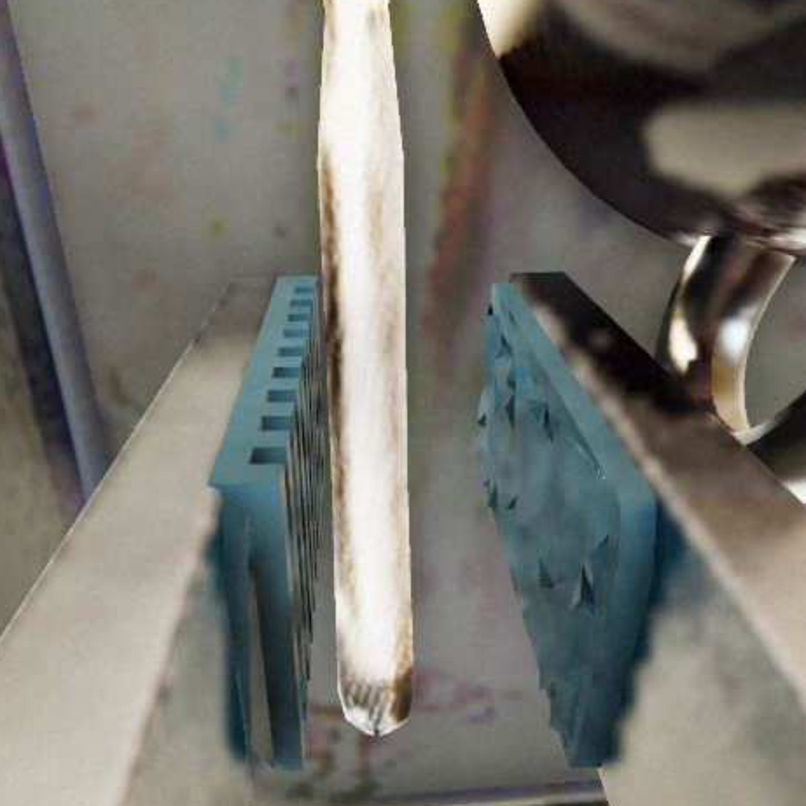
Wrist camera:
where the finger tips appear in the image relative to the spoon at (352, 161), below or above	below
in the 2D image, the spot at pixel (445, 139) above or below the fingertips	above
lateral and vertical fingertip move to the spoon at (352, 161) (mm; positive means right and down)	-5, -21
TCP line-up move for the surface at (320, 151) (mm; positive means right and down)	-9, -22
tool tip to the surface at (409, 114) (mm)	33
